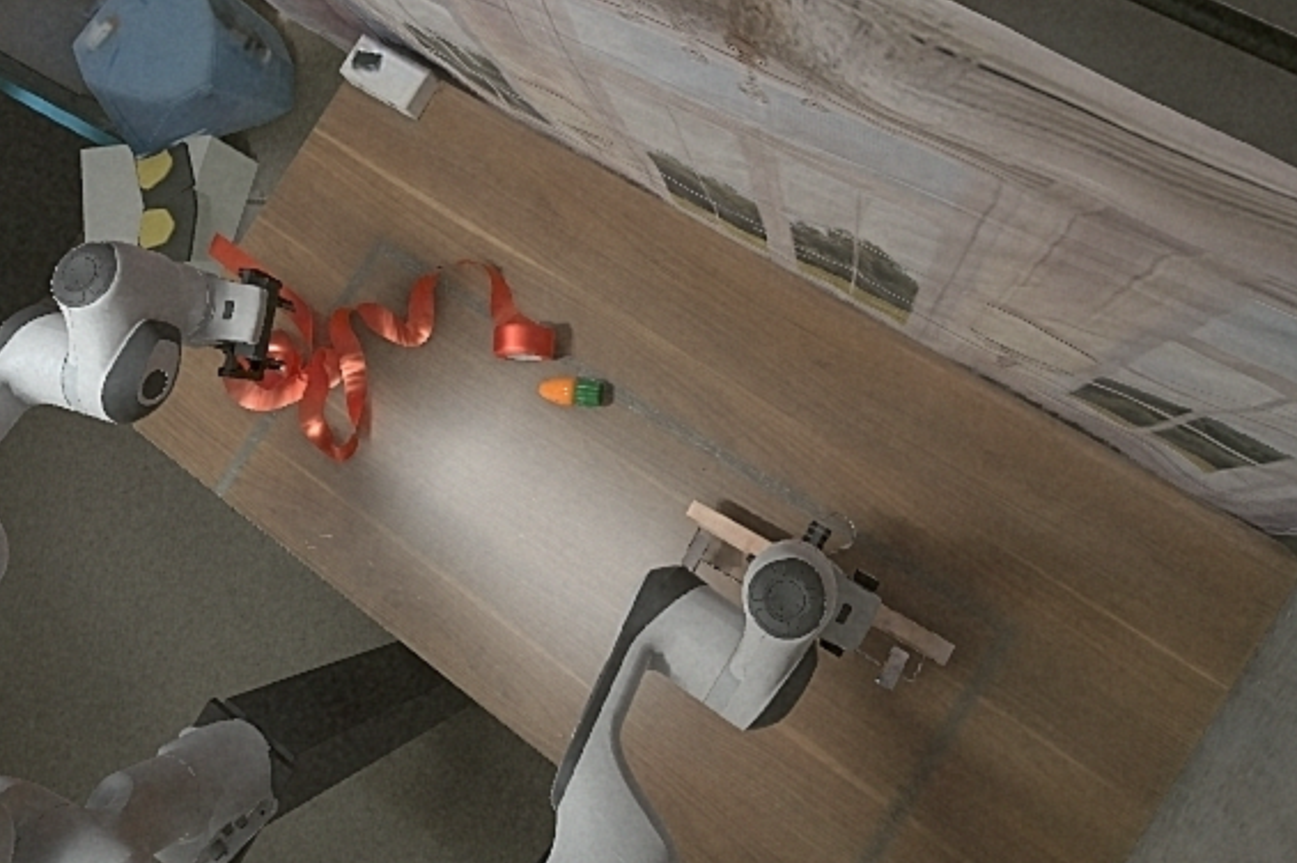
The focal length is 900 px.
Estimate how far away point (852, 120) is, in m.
0.663
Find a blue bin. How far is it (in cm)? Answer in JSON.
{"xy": [184, 28], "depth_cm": 218.2}
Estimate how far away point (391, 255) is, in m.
1.396
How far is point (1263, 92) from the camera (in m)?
1.501
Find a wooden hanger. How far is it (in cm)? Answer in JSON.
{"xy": [933, 643], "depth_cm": 107.4}
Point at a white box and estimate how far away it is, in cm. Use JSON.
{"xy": [412, 97], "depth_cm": 137.7}
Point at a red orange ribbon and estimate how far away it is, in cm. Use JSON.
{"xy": [315, 389], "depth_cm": 137.0}
